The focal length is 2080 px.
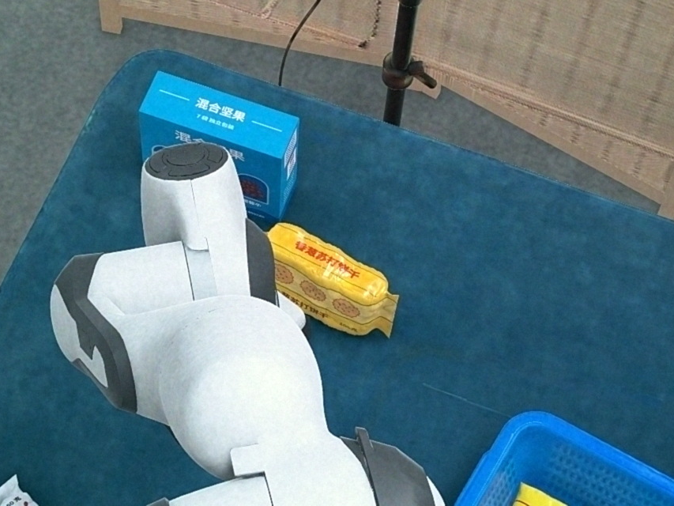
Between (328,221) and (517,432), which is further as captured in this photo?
(328,221)

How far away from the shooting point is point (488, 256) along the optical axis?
2.19 m

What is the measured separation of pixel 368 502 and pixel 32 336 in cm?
89.3

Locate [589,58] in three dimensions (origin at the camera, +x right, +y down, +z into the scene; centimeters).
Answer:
(34.5, -26.5, 283.4)

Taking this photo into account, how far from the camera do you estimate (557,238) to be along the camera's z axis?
2.20 metres

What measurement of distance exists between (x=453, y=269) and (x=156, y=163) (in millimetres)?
559

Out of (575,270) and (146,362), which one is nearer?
(146,362)

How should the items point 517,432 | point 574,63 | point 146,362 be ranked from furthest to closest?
1. point 574,63
2. point 517,432
3. point 146,362

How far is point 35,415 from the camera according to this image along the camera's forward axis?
2.09 meters

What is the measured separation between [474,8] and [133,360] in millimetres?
1515

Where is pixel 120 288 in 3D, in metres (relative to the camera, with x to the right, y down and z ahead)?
(-0.171, 0.028, 1.636)

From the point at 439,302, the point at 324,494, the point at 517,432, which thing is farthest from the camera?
the point at 439,302

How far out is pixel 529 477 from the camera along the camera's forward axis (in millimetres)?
2049

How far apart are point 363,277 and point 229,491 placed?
0.78 m

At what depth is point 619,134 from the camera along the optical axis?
294.1 cm

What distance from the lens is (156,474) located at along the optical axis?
206.2 cm

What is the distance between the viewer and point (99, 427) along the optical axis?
6.833ft

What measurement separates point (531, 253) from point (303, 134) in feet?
0.92

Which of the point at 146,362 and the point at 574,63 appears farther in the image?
the point at 574,63

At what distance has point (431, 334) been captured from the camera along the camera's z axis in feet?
7.04

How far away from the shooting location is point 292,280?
6.899 feet

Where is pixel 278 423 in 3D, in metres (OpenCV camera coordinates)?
(-0.038, 0.109, 1.333)

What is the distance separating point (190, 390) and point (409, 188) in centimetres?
91.0
